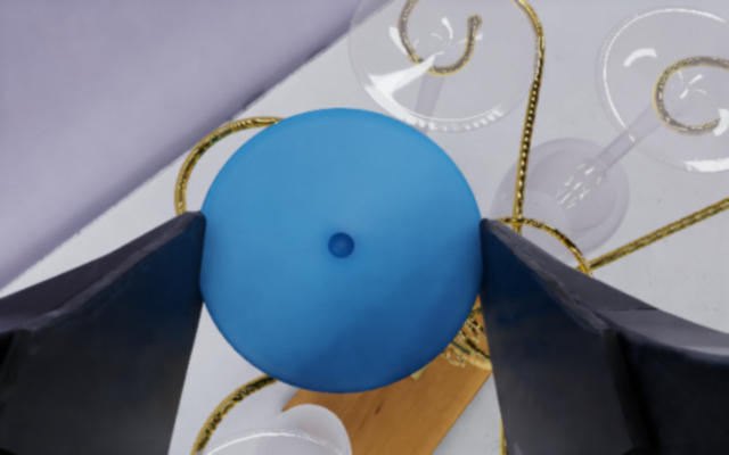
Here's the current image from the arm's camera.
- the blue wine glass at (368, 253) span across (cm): 7.2
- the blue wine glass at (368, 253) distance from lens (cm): 14.7
